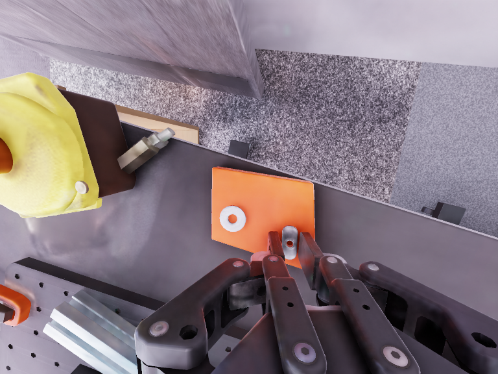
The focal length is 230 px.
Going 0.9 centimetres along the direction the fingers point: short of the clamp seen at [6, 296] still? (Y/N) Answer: Y.
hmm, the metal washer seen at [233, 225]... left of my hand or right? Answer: left
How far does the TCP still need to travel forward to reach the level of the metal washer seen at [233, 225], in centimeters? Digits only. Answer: 0.6
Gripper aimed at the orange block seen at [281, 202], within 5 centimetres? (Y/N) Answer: Y.
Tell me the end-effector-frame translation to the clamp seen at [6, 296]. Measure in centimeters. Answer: 24.2 left, 6.2 down and 2.2 forward
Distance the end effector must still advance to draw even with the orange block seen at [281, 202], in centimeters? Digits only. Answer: 0.6
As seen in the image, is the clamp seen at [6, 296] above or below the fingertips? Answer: Below.
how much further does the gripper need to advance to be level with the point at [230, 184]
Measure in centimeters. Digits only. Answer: 1.1
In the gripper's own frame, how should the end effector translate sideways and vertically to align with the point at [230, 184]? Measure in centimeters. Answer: 4.2 left and 4.2 up
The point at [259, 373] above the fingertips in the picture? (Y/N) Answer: N.
